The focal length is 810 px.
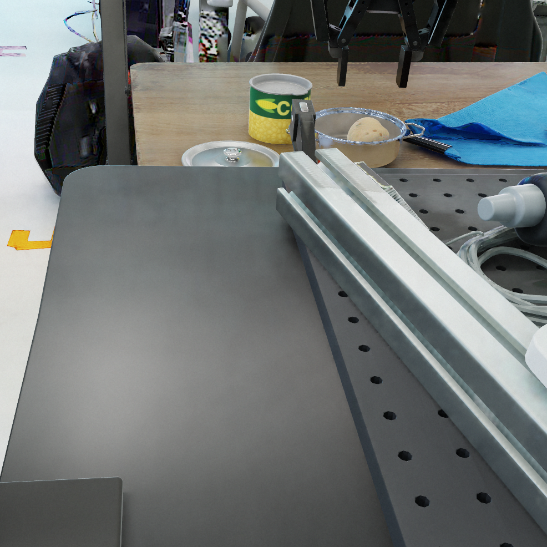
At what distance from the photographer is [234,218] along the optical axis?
0.537m

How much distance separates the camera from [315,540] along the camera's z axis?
0.308 meters

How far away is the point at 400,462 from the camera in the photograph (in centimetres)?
33.0

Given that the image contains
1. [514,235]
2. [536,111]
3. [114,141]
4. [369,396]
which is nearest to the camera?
[369,396]

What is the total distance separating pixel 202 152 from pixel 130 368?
1.457ft

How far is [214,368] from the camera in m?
0.397

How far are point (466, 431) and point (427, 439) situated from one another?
0.055 feet

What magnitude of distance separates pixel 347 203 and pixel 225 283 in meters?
0.084

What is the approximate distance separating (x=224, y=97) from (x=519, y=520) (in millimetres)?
730

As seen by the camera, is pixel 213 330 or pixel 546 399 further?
pixel 213 330

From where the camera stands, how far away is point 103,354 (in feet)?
1.315

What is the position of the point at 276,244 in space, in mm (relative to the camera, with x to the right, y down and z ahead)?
(2, -18, 510)

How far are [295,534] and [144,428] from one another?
0.283ft

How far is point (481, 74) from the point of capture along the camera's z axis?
3.569 feet

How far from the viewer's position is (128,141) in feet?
3.353

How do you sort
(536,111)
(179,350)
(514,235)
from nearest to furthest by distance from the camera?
(179,350)
(514,235)
(536,111)

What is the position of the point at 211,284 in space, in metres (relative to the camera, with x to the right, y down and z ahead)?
(-0.036, 0.006, 0.464)

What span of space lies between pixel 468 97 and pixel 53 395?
0.768m

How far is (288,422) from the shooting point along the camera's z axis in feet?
1.199

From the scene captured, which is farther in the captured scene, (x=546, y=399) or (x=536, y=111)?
(x=536, y=111)

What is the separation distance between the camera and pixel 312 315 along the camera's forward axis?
44.2 centimetres

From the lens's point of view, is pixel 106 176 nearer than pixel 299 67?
Yes

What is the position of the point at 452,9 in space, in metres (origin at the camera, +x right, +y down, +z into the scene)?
(0.163, -0.241, 0.735)
